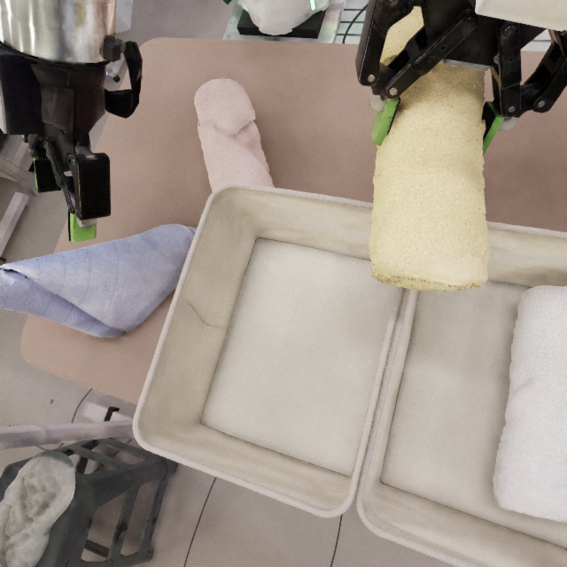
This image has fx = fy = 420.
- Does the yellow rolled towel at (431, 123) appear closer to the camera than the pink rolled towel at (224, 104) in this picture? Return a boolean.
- true
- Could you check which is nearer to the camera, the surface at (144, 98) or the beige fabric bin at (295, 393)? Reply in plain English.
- For the surface at (144, 98) versus the beige fabric bin at (295, 393), closer to the camera is the beige fabric bin at (295, 393).
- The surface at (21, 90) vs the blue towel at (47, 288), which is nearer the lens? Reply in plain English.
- The surface at (21, 90) and the blue towel at (47, 288) differ in depth, and the closer of them is the surface at (21, 90).
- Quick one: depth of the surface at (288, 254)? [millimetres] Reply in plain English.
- The range from the camera to the surface at (288, 254) is 572 millimeters.
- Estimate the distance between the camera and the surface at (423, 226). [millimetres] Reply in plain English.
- The surface at (423, 226) appears at a camera distance of 280 millimeters.
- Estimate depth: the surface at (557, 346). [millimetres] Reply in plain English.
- The surface at (557, 346) appears at a camera distance of 393 millimeters.
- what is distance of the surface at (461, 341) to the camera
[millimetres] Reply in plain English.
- The surface at (461, 341) is at a depth of 491 millimeters.
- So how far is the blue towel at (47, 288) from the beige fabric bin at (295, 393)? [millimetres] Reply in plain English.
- The blue towel at (47, 288) and the beige fabric bin at (295, 393) sit about 314 millimeters from each other.
